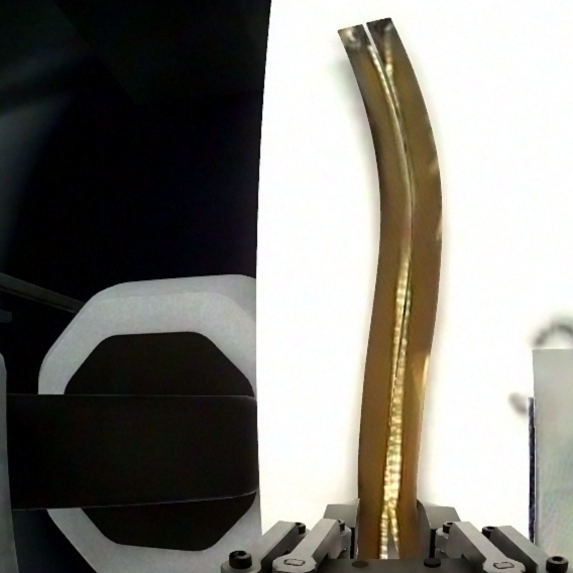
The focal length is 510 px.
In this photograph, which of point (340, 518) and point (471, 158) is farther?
point (471, 158)

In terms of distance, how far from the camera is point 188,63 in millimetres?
1016

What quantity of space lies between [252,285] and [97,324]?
24.7cm

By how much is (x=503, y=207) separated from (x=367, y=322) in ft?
0.30

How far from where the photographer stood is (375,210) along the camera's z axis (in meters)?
0.25

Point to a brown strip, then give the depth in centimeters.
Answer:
(389, 464), 20.8 centimeters

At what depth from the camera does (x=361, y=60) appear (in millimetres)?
255

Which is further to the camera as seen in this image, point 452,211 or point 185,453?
point 185,453

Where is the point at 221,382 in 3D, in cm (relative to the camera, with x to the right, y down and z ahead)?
(-9.1, 13.0, 68.2)

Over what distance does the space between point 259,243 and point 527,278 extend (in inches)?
5.28

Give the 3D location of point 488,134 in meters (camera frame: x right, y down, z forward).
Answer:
(0.104, -0.085, 0.249)

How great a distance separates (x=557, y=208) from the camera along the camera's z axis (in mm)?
234

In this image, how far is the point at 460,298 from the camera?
9.13 inches

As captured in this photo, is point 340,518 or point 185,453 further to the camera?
point 185,453

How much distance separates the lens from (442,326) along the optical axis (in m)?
0.23

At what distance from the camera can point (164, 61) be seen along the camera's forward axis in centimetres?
100.3

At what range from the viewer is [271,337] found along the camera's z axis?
244 mm

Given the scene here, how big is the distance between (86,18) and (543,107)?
2.960 feet
